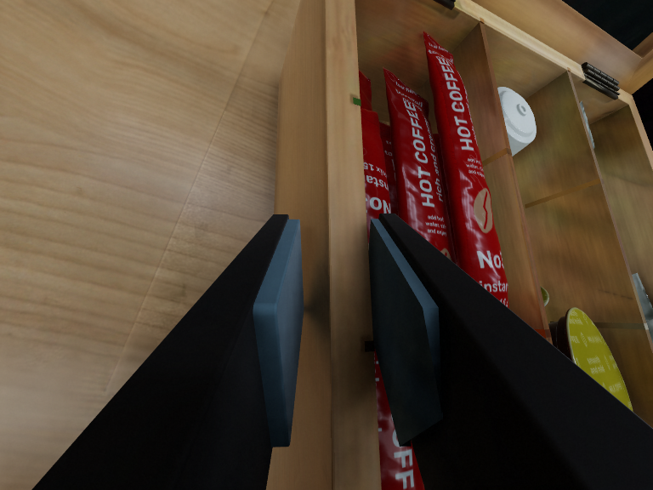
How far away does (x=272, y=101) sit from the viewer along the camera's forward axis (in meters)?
0.160

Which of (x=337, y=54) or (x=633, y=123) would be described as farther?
(x=633, y=123)

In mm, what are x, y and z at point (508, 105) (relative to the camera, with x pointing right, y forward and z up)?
(96, 138, 74)

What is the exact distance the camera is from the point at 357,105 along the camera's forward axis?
79 mm

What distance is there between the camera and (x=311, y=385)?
67 mm

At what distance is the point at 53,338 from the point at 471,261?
155 millimetres

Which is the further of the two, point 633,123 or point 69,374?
point 633,123

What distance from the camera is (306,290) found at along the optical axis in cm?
7.8

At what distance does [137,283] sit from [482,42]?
0.618 ft

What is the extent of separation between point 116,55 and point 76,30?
0.019 meters

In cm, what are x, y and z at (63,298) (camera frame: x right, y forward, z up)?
(-10.3, 10.2, -2.1)

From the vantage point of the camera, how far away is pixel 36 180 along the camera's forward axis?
0.352 ft

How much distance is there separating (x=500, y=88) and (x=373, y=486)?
185 millimetres

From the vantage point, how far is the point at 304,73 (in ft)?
0.335

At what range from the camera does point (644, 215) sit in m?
0.163

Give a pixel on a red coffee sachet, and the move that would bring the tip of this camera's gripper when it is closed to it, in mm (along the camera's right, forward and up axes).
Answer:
(468,189), offset (50, 21, 26)

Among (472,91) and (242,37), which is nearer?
(472,91)

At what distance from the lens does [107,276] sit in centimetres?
10.9
